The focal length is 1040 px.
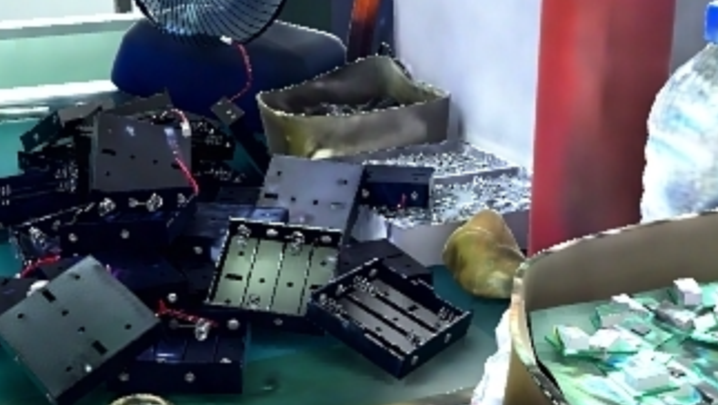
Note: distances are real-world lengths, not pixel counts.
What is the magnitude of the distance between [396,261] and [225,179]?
194 mm

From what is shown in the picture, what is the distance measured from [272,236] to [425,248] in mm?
101

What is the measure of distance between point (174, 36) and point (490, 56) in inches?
12.95

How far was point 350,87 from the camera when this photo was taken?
2.875 ft

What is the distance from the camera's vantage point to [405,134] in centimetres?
78.0

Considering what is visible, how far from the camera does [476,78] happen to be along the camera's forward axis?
0.776 m

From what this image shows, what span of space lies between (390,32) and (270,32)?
0.378 feet

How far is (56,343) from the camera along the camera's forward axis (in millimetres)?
463

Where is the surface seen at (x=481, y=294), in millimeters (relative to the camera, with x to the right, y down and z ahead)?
(65, 50, 582)

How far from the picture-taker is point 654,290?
0.439 m

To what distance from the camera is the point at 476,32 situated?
76.7 cm

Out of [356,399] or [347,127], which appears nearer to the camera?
[356,399]

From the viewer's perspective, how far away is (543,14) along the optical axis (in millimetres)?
568

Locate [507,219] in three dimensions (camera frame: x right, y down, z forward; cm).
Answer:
(8.8, 1.0, 64.4)

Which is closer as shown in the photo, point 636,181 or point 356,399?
point 356,399

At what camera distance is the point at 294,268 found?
562mm
